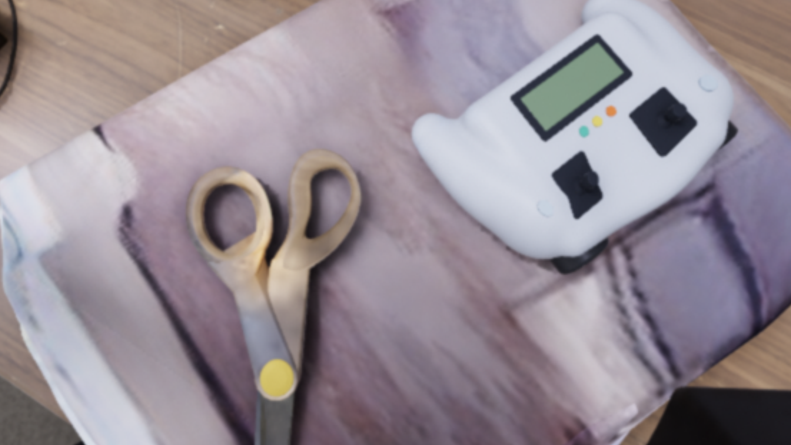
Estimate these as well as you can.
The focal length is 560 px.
The white controller — how wide is it in reality? Give it in centimeters. Tell me briefly. I'd say 9.0 centimeters.
